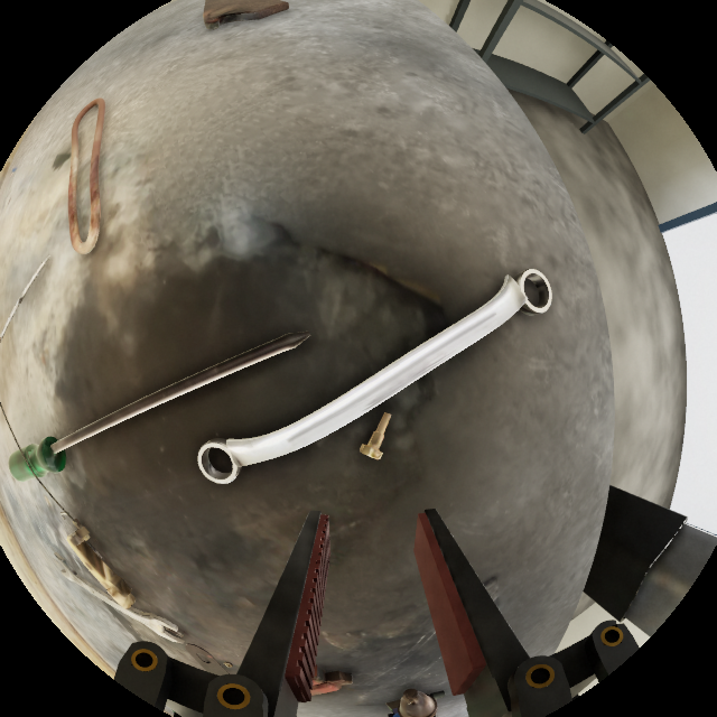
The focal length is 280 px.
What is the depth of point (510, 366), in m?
0.159
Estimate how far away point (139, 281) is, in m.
0.137
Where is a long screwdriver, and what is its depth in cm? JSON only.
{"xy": [120, 415], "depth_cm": 12.2}
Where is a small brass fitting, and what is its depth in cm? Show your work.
Pixel: (372, 452)
Endpoints: (368, 455), (389, 413)
Apparent size = √((389 - 368)² + (455 - 413)²) = 47 px
True size ≈ 2.5 cm
Distance from the camera = focal length × true size / apparent size = 280 × 2.5 / 47 = 14.9 cm
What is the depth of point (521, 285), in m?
0.149
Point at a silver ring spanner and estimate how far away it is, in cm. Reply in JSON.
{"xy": [283, 444], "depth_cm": 13.0}
